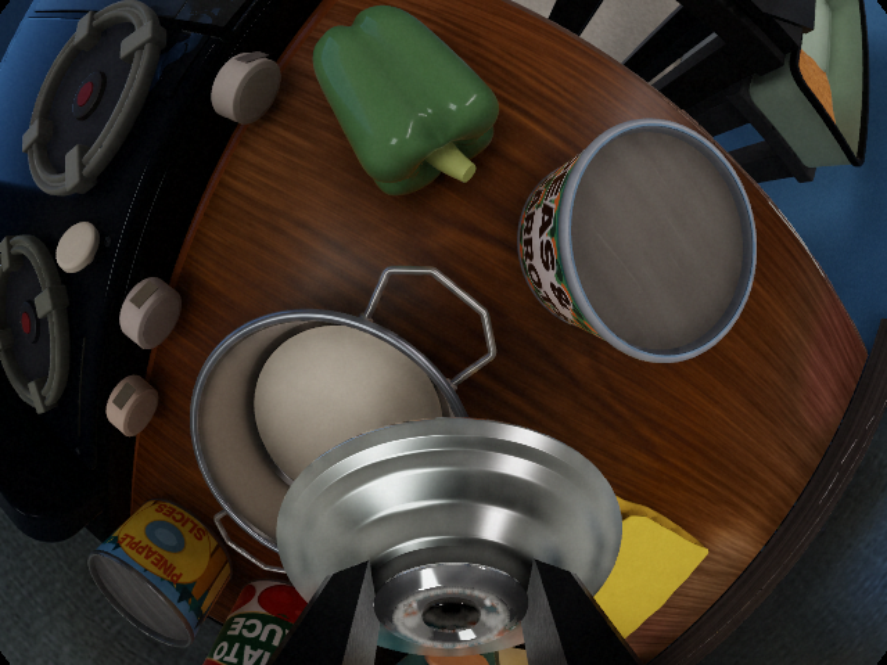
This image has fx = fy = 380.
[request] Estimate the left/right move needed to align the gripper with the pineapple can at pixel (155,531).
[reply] 143 mm left
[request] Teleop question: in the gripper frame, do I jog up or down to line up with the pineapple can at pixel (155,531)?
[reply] down
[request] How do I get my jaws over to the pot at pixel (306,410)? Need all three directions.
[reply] 56 mm left; 17 mm up; 72 mm forward
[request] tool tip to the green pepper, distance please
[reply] 119 mm
